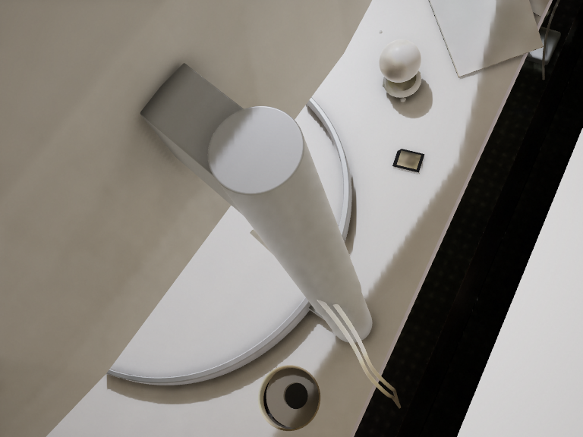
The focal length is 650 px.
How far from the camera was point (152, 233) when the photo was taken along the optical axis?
0.452 m

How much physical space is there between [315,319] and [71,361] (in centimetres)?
32.7

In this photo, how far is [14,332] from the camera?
14.88 inches

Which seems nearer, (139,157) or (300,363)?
(139,157)

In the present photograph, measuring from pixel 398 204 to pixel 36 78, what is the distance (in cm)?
51.2

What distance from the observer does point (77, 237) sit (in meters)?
0.380

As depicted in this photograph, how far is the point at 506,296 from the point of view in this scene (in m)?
1.466

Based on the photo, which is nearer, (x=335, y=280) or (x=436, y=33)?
(x=335, y=280)

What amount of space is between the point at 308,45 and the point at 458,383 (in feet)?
3.647

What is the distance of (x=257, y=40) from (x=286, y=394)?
45.5 cm

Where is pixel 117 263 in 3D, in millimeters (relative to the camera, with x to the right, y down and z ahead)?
(-117, 30, 434)

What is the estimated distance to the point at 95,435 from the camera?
732 millimetres

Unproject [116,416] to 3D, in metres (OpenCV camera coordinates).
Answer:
(-0.199, 0.224, 0.735)

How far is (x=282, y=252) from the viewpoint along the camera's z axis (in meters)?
0.389

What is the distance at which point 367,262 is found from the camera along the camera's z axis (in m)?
0.735

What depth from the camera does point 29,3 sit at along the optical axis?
0.941ft

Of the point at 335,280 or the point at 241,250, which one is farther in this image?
the point at 241,250
